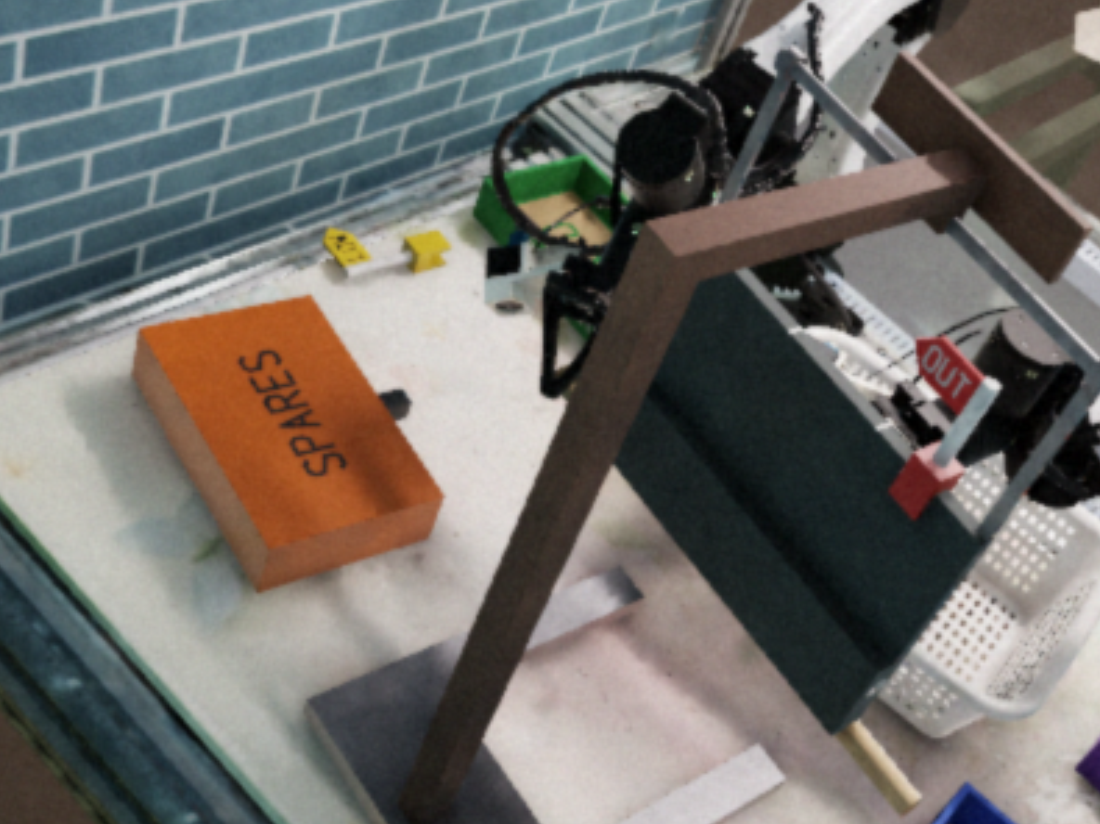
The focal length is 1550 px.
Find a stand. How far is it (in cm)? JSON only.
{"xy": [803, 496], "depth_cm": 98.0}
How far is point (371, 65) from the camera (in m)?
1.359
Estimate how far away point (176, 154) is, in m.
1.246
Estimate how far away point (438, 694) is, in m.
1.085
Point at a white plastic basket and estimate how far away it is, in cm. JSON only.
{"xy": [1045, 597], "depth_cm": 136.3}
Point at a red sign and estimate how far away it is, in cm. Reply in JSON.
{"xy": [934, 471], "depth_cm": 89.0}
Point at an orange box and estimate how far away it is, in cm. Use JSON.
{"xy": [274, 424], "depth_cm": 114.9}
